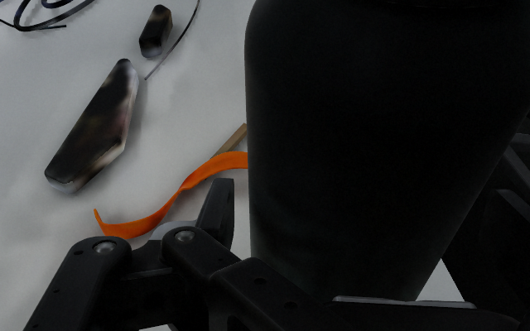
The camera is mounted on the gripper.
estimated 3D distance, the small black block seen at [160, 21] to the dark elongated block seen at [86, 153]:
17.5 centimetres
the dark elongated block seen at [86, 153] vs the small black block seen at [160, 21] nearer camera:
the dark elongated block
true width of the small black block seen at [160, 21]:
2.5 centimetres
